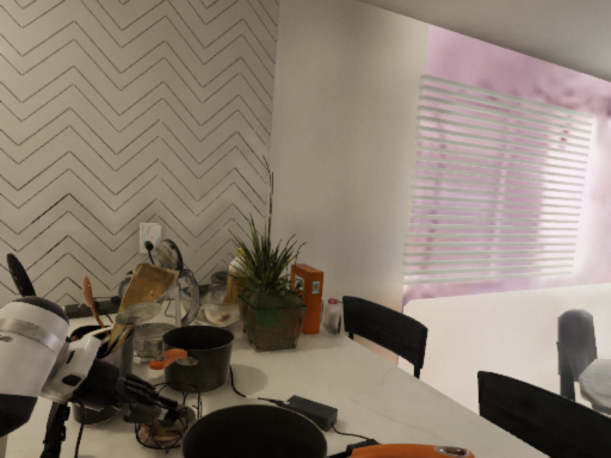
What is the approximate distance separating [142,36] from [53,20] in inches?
11.10

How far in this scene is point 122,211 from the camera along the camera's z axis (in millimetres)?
1661

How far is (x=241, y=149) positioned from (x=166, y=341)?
971mm

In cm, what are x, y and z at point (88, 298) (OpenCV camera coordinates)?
(-50.4, 16.3, 104.4)

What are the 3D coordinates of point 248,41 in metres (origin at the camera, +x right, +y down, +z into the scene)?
(-0.229, -0.760, 1.813)

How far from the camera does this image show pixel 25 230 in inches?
59.84

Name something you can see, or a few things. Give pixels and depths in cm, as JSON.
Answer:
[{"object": "potted plant", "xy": [263, 329], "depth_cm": 129.4}, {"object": "small pot", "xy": [193, 358], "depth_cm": 100.9}, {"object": "black chair", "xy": [377, 327], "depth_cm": 173.3}, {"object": "brown wooden spoon", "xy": [85, 280], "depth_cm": 107.3}]

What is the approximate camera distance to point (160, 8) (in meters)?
1.638

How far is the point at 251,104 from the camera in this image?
1.851 metres

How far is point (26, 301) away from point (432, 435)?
0.792 m

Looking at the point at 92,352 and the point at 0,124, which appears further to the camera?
the point at 0,124

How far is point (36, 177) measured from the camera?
4.971 feet

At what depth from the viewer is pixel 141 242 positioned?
5.585 feet

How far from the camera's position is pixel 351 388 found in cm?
112.3

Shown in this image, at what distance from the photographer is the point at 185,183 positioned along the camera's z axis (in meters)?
1.761

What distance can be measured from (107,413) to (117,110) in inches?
43.51

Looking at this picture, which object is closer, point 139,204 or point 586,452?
point 586,452

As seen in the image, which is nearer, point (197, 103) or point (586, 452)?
point (586, 452)
